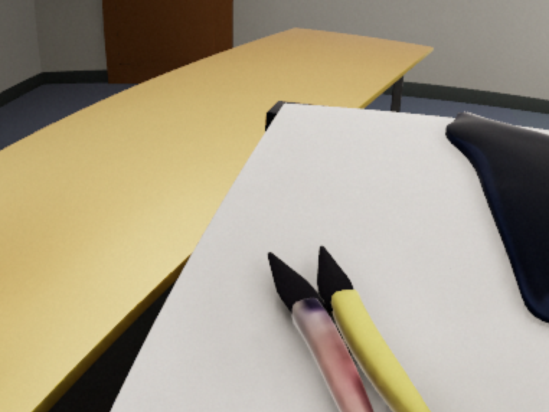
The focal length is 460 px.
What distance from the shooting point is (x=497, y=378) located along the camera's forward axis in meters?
0.124

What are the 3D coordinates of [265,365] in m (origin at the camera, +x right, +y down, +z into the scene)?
(-0.004, 0.048, 0.136)

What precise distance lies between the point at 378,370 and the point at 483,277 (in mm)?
73

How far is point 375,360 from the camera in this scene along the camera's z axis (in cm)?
12.3

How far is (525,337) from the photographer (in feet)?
0.448

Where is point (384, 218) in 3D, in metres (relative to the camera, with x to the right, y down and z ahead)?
(0.050, 0.006, 0.206)

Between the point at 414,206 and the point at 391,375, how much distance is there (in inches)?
4.47

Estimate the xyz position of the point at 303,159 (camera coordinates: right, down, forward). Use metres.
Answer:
(0.016, -0.027, 0.263)

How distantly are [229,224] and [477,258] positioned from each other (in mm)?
108

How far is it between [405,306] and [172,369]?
0.082 m

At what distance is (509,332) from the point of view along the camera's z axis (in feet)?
0.459

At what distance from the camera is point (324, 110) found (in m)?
0.337

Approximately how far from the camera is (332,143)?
0.282m

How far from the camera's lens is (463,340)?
0.139 meters

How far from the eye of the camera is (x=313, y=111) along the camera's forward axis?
33.4 cm

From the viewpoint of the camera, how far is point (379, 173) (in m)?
0.246
